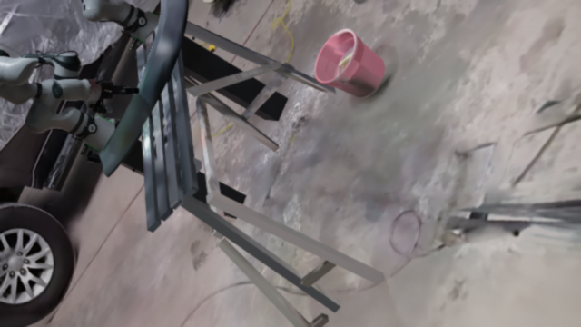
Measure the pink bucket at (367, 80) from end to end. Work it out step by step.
Actual size: about 33.0 cm
Opposite edges: (324, 44), (372, 92)
Apparent size = sqrt((372 - 324)^2 + (92 - 44)^2) = 68 px
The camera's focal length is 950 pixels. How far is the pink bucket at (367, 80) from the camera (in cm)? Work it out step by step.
Depth = focal length * actual size / apparent size = 950 * 33.0 / 68 = 461.0 cm
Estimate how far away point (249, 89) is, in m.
4.875
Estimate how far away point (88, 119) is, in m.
4.380
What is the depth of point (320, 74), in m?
4.490
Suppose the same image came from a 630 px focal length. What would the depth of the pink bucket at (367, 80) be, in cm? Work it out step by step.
Depth = focal length * actual size / apparent size = 630 * 33.0 / 68 = 305.7 cm
